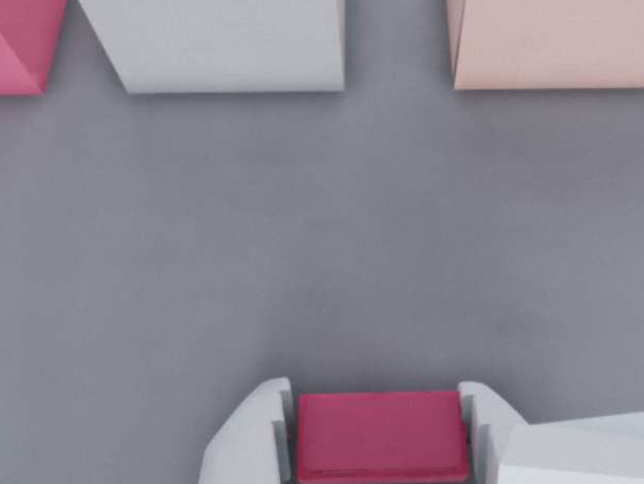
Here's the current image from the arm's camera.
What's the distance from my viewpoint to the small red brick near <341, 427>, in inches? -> Maybe 5.2 in.
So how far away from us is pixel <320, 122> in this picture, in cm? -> That's 19.4 cm.
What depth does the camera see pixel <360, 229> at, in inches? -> 7.0 in from the camera.
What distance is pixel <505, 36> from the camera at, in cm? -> I'd say 17.5 cm.
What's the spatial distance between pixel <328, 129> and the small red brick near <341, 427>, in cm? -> I get 9.0 cm.
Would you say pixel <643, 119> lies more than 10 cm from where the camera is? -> yes
